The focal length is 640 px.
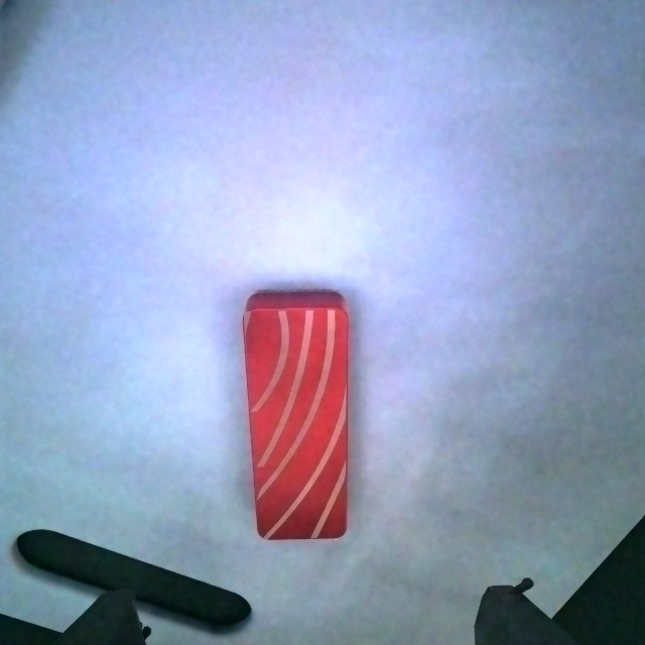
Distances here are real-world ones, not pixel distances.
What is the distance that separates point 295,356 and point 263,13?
8.0 cm

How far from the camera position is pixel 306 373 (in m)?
0.164

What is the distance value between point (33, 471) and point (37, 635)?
82mm

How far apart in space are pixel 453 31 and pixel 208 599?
0.195 metres

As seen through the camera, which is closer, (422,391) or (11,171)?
(11,171)

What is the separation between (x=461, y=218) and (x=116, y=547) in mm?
147

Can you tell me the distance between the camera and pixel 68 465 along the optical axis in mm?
189

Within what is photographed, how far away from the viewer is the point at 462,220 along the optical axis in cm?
16.0

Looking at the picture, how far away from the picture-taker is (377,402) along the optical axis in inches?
7.17

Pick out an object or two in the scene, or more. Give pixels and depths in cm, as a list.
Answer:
- toy salmon slice [296,334]: 15.9 cm

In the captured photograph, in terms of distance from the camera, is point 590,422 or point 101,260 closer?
point 101,260

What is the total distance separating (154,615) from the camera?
0.219 metres

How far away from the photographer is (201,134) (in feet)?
0.491

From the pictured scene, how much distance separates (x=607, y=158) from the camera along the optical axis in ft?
0.505

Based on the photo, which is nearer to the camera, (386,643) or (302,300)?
(302,300)

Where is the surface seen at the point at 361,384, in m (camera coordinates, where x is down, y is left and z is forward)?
(0.017, -0.011, 0.179)

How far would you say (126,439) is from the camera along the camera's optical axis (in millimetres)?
186

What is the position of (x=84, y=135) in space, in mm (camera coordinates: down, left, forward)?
(-44, 56, 149)
